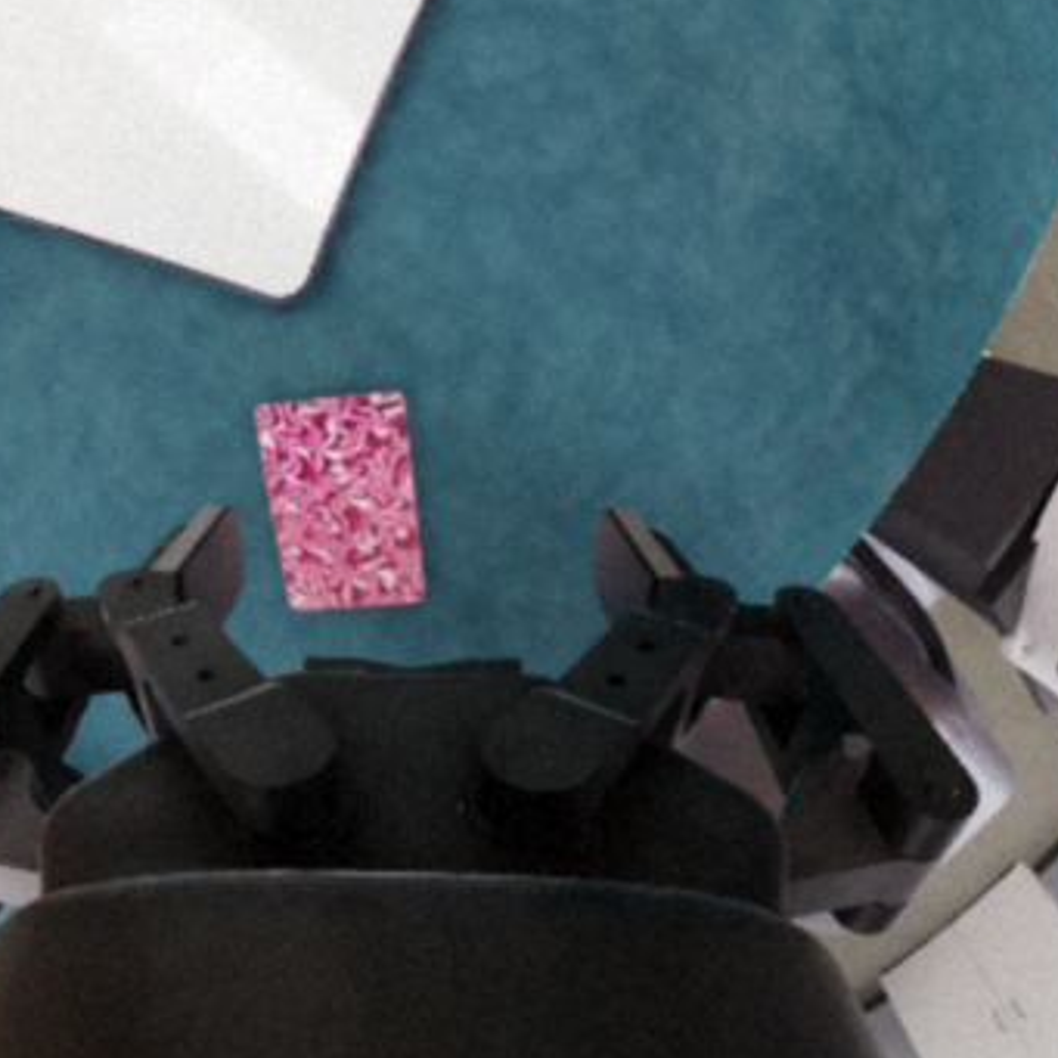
**Question:** What does the pink card measure across? Give it in mm. Just the number.
**Answer:** 58

